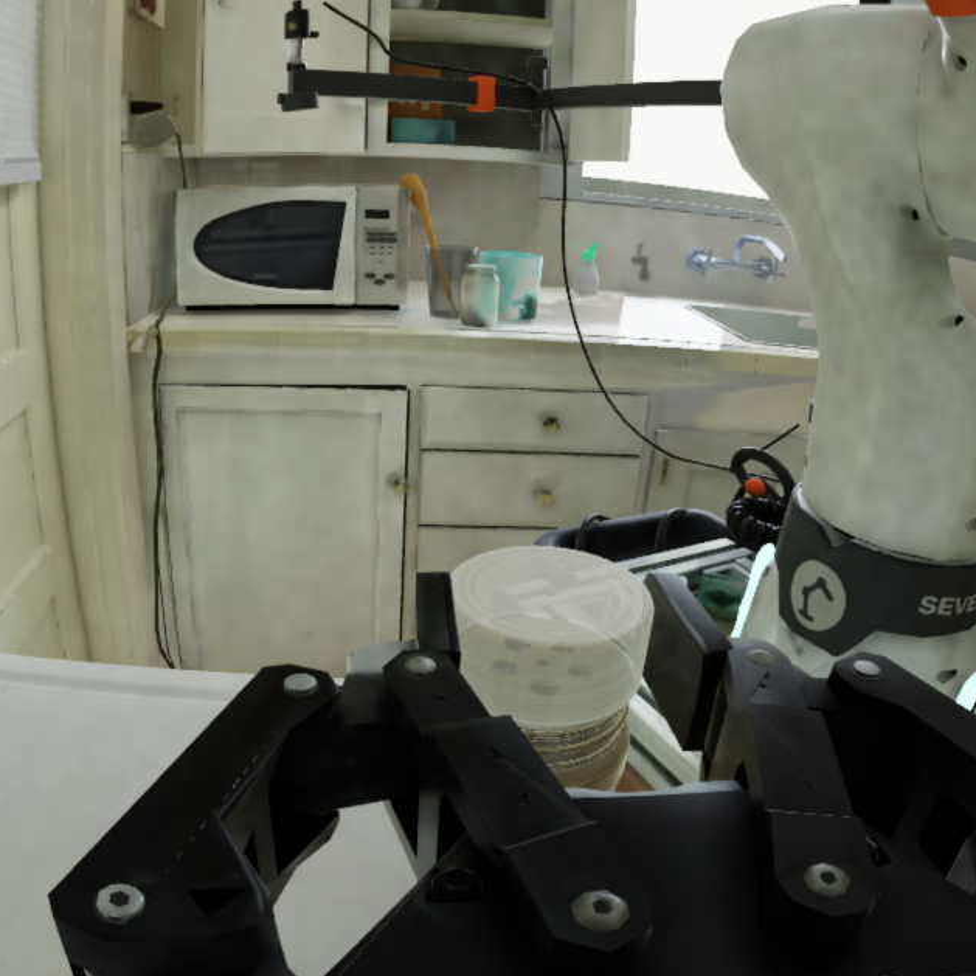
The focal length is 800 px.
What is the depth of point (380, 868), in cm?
24.2
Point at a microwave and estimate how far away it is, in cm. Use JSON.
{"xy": [290, 236], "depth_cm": 151.5}
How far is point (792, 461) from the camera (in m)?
1.545
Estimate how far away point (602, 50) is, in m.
1.263
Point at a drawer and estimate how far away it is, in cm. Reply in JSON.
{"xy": [553, 430], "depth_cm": 148.7}
